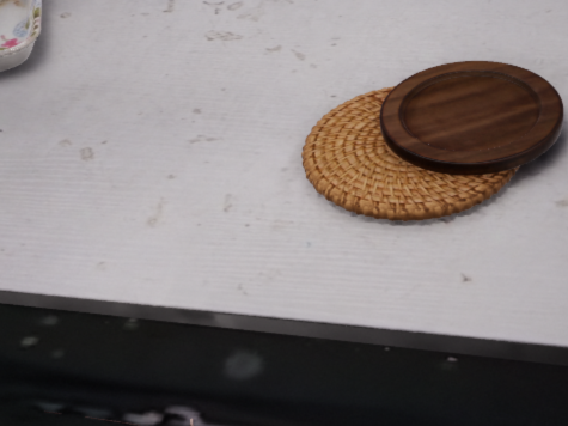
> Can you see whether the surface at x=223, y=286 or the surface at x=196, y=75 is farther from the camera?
the surface at x=196, y=75
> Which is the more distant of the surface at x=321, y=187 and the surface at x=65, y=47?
the surface at x=65, y=47
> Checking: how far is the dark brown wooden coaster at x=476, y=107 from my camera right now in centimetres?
79.8 cm
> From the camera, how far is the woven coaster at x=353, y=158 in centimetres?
78.4 cm
